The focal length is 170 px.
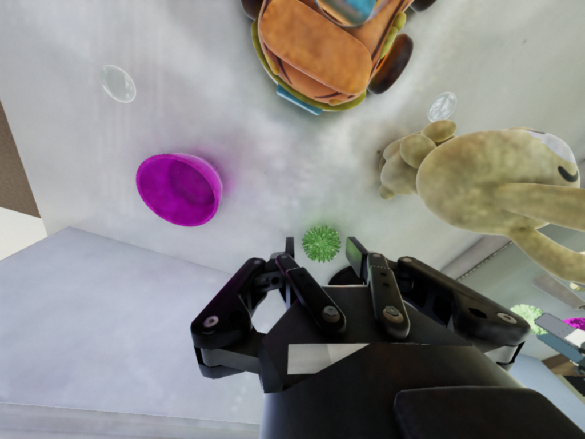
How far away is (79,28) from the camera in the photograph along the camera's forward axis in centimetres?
11.0

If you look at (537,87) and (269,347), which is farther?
(537,87)

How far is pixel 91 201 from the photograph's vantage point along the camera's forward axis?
17.2cm

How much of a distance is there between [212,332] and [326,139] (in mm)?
149

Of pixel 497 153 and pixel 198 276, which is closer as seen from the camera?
pixel 497 153

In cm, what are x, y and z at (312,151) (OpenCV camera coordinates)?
(1.8, -5.9, 15.1)

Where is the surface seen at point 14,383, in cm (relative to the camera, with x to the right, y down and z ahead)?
(-16.8, 9.9, 10.4)

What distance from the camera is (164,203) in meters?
0.151

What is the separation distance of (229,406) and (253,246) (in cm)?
13.5

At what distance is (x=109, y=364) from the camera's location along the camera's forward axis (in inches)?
4.94

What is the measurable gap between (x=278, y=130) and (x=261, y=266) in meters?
0.108

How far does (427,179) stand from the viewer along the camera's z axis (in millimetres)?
92

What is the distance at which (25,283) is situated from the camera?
139 millimetres

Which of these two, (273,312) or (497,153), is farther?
(273,312)

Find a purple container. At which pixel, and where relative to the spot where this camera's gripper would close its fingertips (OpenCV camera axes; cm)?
[164, 186], offset (-14.0, -5.4, -1.9)

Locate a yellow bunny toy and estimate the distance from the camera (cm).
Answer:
(431, 166), 8.9 cm

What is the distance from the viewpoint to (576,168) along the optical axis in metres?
0.065

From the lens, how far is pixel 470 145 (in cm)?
7.5

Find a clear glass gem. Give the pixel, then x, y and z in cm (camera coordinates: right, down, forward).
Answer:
(118, 78), at (-11.9, -9.6, 11.7)

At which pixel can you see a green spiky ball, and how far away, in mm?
(323, 240), 167 mm

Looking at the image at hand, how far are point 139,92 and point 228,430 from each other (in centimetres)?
25.1
